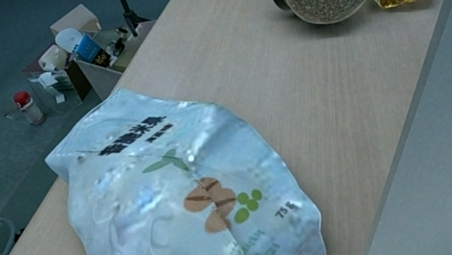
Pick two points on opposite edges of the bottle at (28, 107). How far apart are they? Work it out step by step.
True span ≈ 17.4 cm
Endpoints: (18, 92), (38, 123)
Span in pixels = √((38 - 18)² + (123 - 92)²) = 37 px
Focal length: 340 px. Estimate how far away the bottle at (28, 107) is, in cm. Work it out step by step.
Depth = focal length · true span / span in pixels = 340 · 17.4 / 37 = 159.9 cm
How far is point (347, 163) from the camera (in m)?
0.21
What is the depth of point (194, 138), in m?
0.18
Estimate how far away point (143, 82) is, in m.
0.33
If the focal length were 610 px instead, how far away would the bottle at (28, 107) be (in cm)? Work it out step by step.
Depth = focal length · true span / span in pixels = 610 · 17.4 / 37 = 286.9 cm
